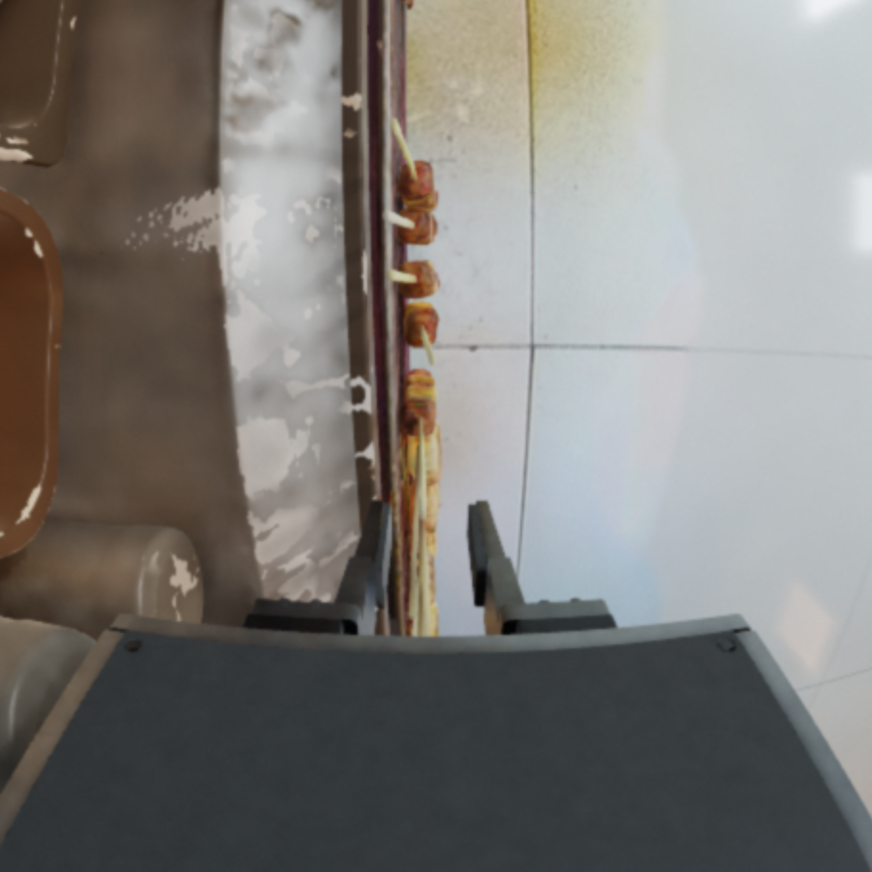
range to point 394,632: 55.9 centimeters.
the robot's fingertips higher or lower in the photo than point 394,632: Higher.
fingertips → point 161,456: 12.6 centimeters.
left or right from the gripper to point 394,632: Left.
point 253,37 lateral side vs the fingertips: Left.
